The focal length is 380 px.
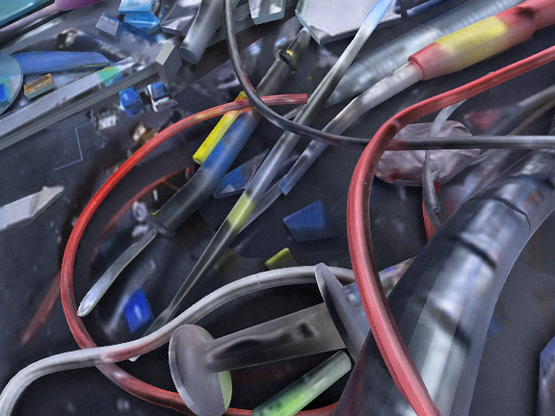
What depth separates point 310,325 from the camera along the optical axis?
0.092 metres

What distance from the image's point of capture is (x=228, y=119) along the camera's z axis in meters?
0.136

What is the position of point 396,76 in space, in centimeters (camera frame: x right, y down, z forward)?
(4.1, -4.5, 12.6)

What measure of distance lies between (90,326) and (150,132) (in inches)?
2.92

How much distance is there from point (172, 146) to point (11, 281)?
0.075 m

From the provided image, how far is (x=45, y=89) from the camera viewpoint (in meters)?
0.166

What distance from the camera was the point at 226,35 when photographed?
14.1 centimetres

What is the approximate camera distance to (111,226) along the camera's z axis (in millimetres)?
143

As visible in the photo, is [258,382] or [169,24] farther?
[169,24]

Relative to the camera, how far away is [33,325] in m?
0.136

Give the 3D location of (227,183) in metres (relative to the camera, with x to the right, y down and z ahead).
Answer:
(-0.017, -0.009, 0.134)

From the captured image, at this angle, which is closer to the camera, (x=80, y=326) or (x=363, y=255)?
(x=363, y=255)

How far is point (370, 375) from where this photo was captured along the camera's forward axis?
0.059 m

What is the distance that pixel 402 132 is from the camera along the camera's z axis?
12.0 cm

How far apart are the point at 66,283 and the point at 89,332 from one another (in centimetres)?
1.9

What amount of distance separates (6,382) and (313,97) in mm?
138

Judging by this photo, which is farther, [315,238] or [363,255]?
[315,238]
